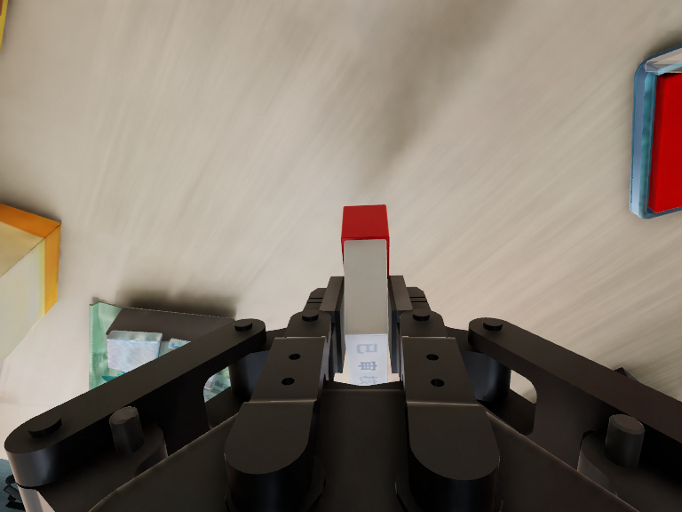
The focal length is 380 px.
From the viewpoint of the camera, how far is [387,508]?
2.11 inches

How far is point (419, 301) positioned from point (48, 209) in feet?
0.698

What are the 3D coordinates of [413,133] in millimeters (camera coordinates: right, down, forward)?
(34, -57, 178)

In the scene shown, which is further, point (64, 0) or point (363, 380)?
point (64, 0)

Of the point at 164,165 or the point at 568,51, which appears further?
the point at 164,165

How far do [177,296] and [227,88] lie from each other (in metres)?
0.145

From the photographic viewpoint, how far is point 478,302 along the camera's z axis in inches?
9.66

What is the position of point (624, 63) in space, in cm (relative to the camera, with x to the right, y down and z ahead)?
(11.5, -7.8, 15.5)

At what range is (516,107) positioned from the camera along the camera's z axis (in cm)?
16.8

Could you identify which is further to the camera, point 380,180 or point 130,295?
point 130,295

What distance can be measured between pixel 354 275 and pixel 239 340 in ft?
0.149

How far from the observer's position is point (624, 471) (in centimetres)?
6.6

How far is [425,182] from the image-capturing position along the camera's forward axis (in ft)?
0.635

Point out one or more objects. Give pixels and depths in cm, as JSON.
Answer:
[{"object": "red capped stamp", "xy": [374, 265], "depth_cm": 13.2}]

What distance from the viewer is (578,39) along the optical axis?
5.94 inches

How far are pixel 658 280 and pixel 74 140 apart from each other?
32.8cm

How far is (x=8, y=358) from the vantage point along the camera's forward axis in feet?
1.025

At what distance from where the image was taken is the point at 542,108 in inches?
6.62
